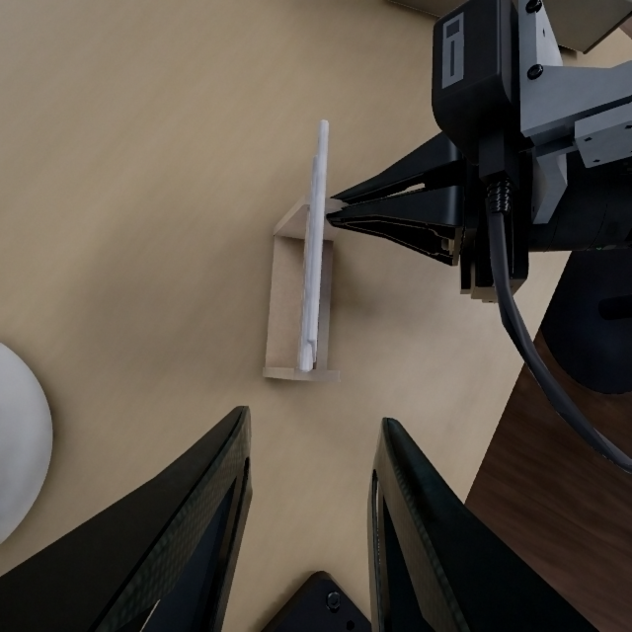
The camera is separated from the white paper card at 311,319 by 0.125 metres.
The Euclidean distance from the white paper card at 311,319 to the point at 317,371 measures 0.086 metres.
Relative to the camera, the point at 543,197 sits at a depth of 0.154 metres.
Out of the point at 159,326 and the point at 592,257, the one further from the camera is the point at 592,257.
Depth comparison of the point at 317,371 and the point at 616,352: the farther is the point at 616,352.
